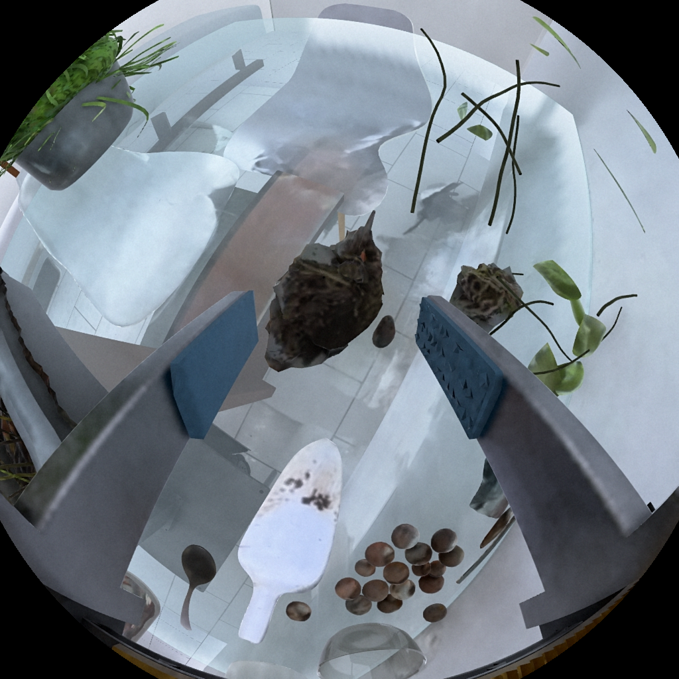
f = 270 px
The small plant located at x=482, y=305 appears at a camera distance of 6.6 in.
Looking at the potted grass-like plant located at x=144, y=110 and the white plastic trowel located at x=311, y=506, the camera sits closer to the white plastic trowel.
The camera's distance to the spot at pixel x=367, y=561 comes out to 6.0 in.
